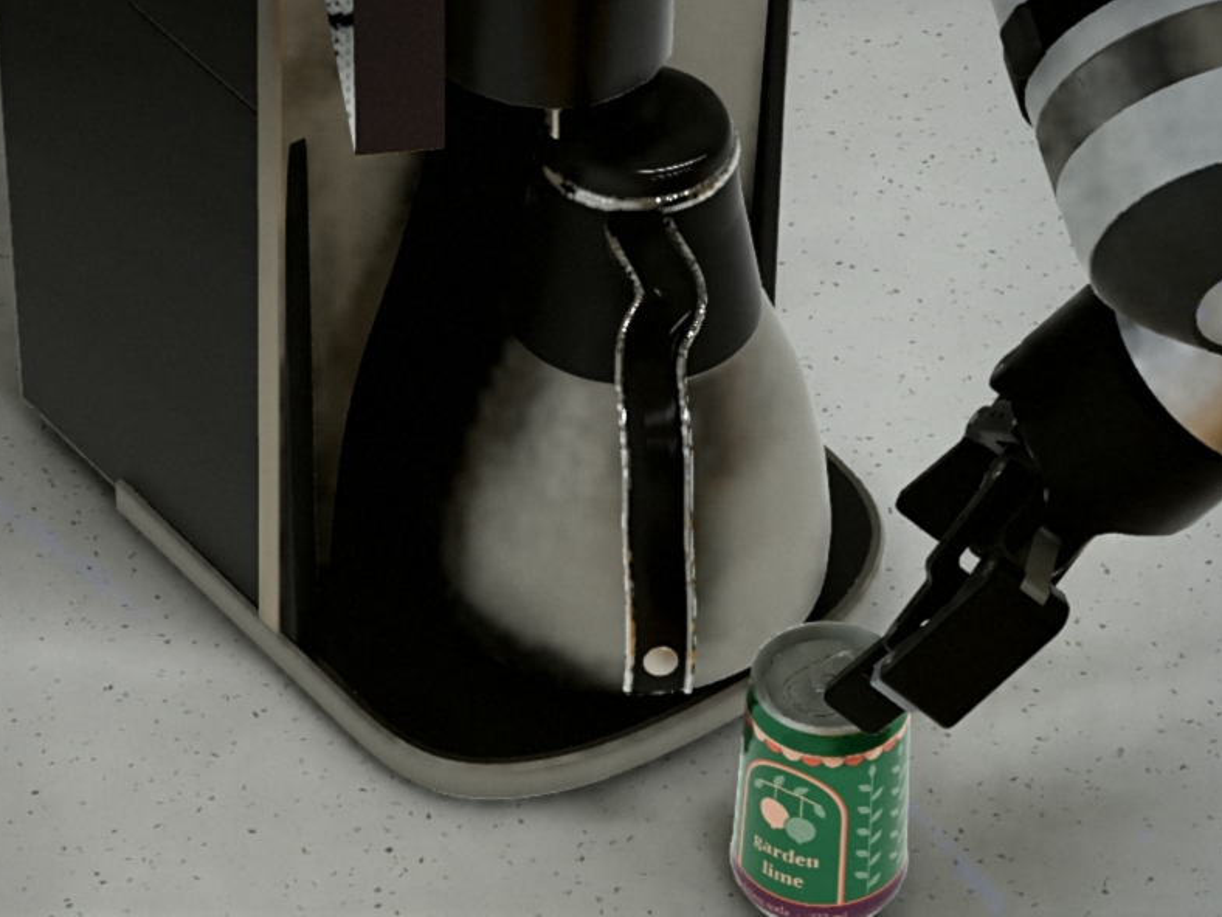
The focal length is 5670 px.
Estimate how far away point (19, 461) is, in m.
2.03
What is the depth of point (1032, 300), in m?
2.09
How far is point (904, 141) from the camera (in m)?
2.16
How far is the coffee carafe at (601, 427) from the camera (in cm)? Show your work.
Real size ≈ 12.8 cm
Edge pixels: (437, 424), (820, 432)
Size in pixels = √((820 - 437)² + (432 - 424)²) = 383 px
Distance = focal length × real size / size in pixels = 5670 × 12.8 / 383 = 189.5 cm
